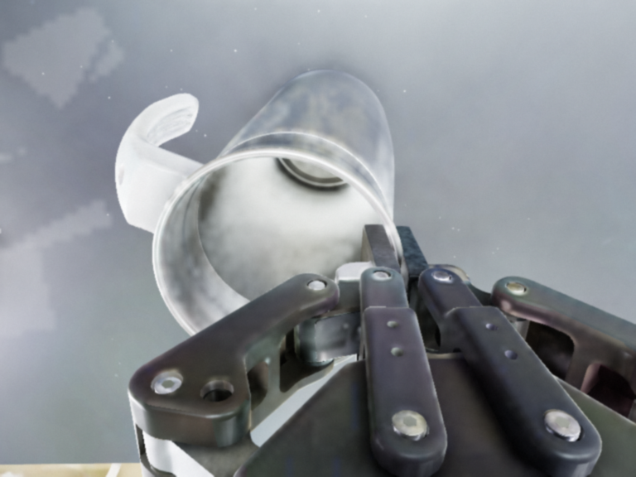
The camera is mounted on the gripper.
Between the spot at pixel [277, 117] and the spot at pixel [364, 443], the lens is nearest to the spot at pixel [364, 443].
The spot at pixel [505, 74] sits 36 centimeters from the camera.
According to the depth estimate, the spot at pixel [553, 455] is 7 centimeters from the camera.
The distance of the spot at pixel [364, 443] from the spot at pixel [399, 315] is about 3 centimeters.
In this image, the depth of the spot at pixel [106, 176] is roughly 41 centimeters.
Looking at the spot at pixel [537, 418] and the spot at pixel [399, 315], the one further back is the spot at pixel [399, 315].
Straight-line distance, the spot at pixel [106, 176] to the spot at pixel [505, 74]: 34 centimeters.
